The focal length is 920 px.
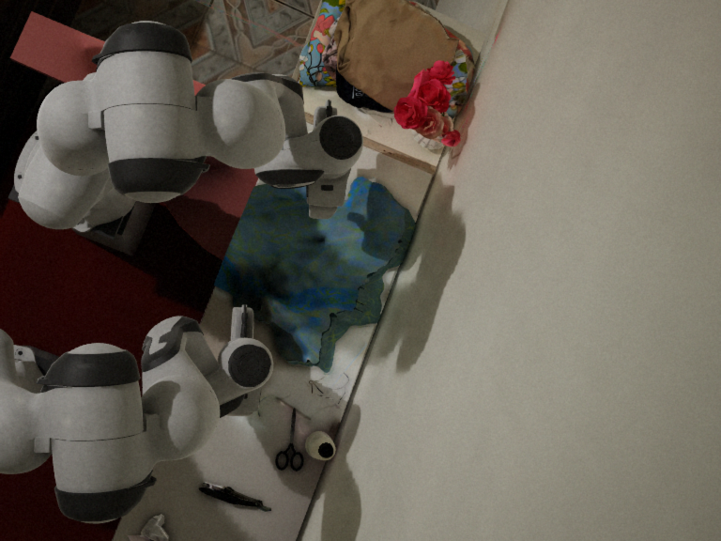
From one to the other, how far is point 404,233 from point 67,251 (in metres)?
0.84

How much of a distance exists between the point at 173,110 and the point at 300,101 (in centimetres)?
42.5

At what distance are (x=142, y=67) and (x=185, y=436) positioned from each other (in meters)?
0.46

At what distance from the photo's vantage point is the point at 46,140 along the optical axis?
1153 mm

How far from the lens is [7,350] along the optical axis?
134.1cm

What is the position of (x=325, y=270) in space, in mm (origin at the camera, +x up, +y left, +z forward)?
(1, 68, 1778)

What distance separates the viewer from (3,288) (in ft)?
7.00

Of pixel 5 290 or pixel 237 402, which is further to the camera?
pixel 5 290

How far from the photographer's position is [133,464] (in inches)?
44.20

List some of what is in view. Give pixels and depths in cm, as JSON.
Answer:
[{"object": "scissors", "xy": [291, 431], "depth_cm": 178.4}, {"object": "white tapered cylinder", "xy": [315, 447], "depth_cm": 169.7}, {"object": "artificial flowers", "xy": [417, 107], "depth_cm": 165.0}, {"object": "blue patterned cloth", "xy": [275, 267], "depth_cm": 178.5}]

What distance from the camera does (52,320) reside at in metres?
2.15

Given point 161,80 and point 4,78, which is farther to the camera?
point 4,78

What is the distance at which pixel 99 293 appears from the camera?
7.130 ft

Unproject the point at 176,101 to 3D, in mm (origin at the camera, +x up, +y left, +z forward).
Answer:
(200, 219, 1094)

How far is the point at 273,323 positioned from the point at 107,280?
59.9 centimetres

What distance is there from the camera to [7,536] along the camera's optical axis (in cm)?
209.5

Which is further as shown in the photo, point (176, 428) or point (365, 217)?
point (365, 217)

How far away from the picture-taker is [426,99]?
167.8cm
